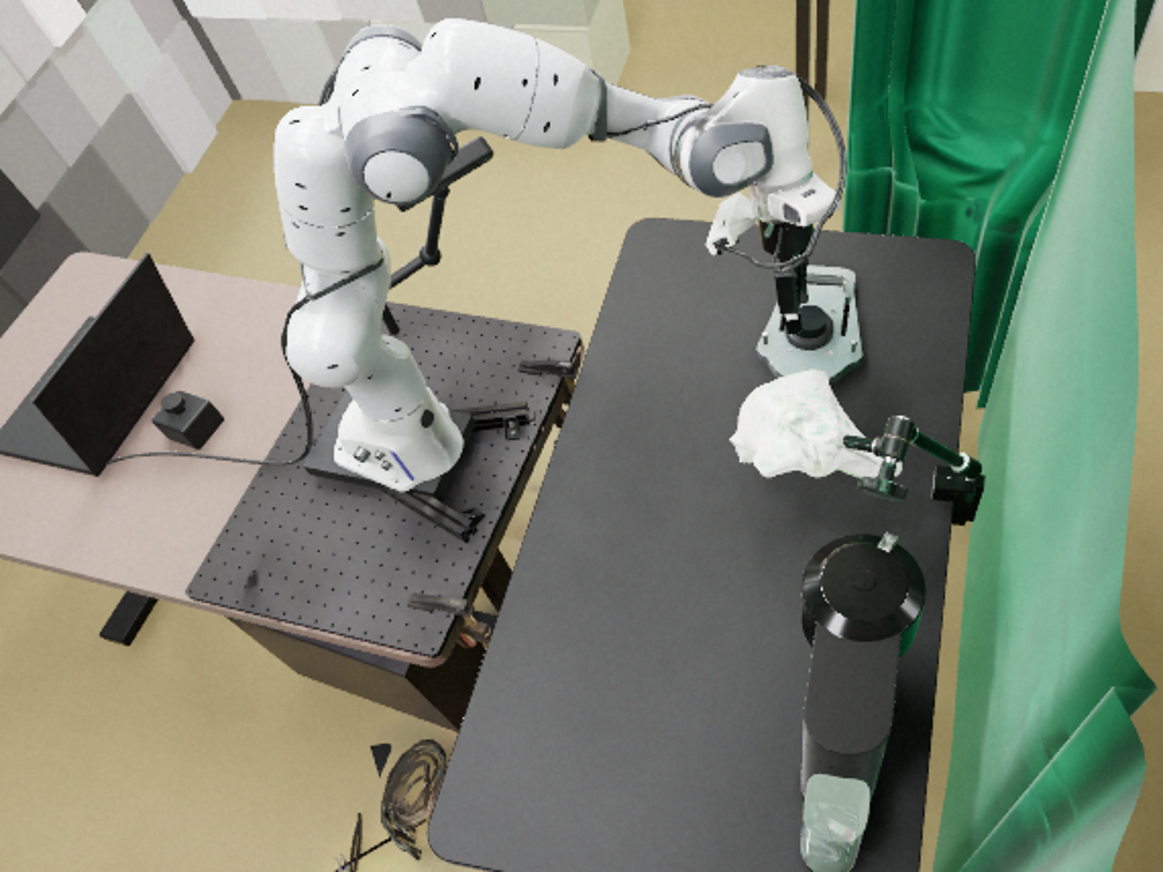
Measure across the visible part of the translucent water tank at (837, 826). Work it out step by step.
Actual size: about 6.9 cm
Opposite edges: (802, 821), (863, 831)
Apparent size = sqrt((863 - 802)^2 + (831 - 821)^2) = 62 px
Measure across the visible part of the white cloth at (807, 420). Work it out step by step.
Actual size: about 16.1 cm
Opposite edges: (806, 472), (808, 371)
Apparent size = sqrt((808 - 806)^2 + (472 - 371)^2) = 101 px
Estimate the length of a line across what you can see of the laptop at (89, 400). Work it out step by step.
Actual size: about 38.8 cm
Opposite edges: (40, 464), (171, 297)
Apparent size = sqrt((171 - 40)^2 + (464 - 297)^2) = 212 px
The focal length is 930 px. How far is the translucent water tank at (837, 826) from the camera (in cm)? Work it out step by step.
Depth = focal length * actual size / apparent size = 930 * 6.9 / 62 = 103.5 cm
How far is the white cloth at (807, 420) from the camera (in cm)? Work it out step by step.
Depth = focal length * actual size / apparent size = 930 * 16.1 / 101 = 148.2 cm
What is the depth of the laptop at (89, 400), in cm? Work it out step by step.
Depth = focal length * actual size / apparent size = 930 * 38.8 / 212 = 170.2 cm
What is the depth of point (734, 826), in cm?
130.3
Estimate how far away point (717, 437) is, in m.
1.626
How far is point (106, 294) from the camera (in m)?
1.948
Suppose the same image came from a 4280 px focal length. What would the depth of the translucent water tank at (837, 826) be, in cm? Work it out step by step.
Depth = focal length * actual size / apparent size = 4280 * 6.9 / 62 = 476.3 cm
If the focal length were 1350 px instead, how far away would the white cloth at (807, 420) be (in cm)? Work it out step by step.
Depth = focal length * actual size / apparent size = 1350 * 16.1 / 101 = 215.2 cm
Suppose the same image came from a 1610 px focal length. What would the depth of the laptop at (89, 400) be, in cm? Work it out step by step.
Depth = focal length * actual size / apparent size = 1610 * 38.8 / 212 = 294.7 cm
